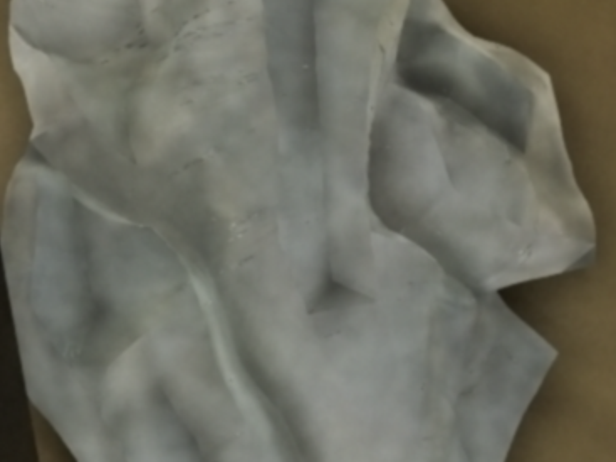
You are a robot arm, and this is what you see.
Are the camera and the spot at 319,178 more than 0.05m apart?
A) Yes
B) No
A
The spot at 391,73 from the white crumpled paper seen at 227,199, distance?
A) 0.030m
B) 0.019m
B
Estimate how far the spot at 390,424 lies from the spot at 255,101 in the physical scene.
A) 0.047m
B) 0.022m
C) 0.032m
C
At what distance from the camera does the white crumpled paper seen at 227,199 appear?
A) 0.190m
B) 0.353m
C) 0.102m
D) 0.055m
C
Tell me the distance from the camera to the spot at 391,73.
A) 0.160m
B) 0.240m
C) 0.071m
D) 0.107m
D
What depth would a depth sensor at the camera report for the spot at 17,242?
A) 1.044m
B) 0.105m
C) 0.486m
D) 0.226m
B
